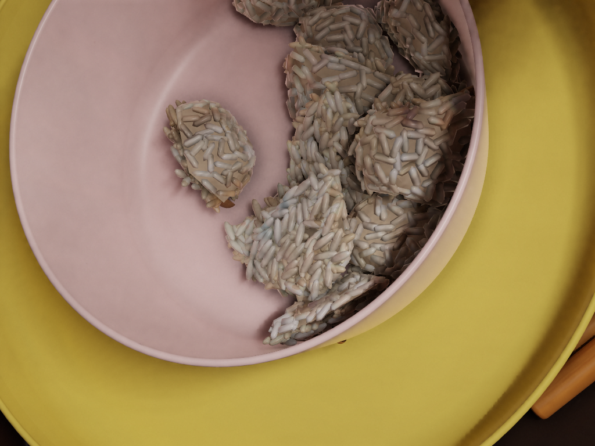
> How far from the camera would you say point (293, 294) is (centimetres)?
39 cm or so.
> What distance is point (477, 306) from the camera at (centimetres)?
It's 39 cm away.
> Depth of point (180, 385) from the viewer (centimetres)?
It's 41 cm away.
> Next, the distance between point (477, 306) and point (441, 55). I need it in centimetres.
About 6 cm.
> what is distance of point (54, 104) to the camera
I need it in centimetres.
Somewhere near 40 cm.
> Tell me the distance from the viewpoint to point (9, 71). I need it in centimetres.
44 cm.
